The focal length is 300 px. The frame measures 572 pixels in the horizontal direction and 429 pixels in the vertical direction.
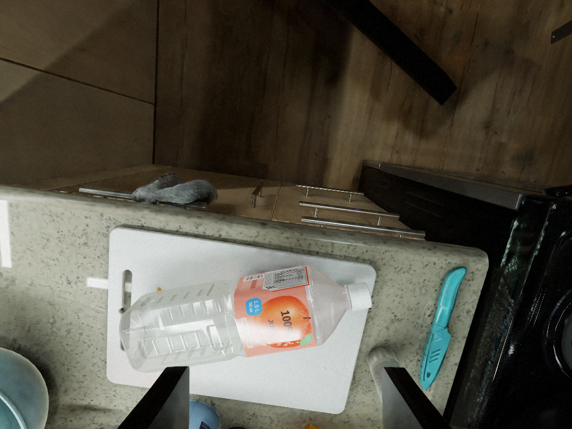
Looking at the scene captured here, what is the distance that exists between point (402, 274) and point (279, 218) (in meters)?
0.259

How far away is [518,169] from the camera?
1.205 metres

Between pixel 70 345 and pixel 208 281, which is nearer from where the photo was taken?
pixel 208 281

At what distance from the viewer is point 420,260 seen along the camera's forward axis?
16.11 inches

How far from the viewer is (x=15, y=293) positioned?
0.433m

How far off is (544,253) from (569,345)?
131 millimetres

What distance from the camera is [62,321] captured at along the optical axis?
44.2 cm

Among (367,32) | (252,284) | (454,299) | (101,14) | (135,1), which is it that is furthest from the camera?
(367,32)

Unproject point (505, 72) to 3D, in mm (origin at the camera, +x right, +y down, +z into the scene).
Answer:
(829, -538, 1126)

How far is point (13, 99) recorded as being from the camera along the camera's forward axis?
0.545 metres

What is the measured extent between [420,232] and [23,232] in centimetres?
58.8

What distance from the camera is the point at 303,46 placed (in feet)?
3.675

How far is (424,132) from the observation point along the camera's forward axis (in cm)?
118.0

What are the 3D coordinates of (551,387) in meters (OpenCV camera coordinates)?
(0.352, 0.229, 0.395)

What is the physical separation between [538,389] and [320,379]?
28.9 cm

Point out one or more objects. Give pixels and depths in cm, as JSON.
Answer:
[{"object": "drawer handle", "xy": [373, 229], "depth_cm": 48.5}, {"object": "turquoise knife", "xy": [456, 273], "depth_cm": 39.9}, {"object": "dark grey panel", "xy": [478, 186], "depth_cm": 46.0}, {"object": "grey towel", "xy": [195, 188], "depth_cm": 50.1}, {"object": "clear plastic bottle", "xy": [286, 301], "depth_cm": 33.4}]

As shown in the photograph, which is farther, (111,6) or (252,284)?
(111,6)

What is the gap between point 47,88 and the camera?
24.31 inches
